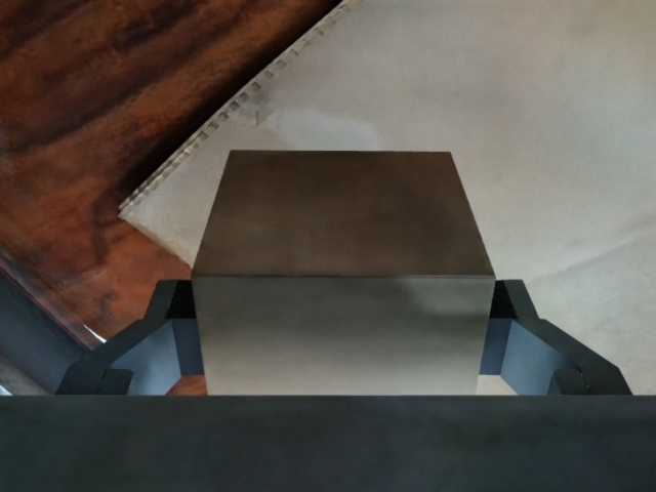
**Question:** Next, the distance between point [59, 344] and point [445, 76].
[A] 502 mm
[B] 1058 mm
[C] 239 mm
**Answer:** [C]

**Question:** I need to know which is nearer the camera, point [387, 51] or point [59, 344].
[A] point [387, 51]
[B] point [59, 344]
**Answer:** [A]

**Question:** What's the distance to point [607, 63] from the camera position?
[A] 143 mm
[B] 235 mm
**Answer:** [B]

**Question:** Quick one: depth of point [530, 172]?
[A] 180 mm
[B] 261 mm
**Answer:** [B]

